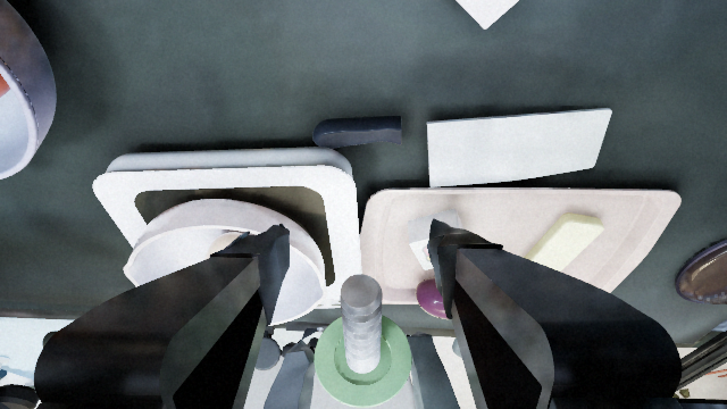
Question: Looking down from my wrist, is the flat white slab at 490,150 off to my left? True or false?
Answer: False.

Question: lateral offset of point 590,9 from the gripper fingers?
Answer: 113 millimetres to the right.

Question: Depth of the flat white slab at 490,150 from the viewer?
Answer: 284 millimetres.

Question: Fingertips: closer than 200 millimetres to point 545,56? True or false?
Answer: True.

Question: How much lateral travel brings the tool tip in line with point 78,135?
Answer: 173 millimetres to the left.

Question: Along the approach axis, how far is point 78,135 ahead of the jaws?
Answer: 139 millimetres.

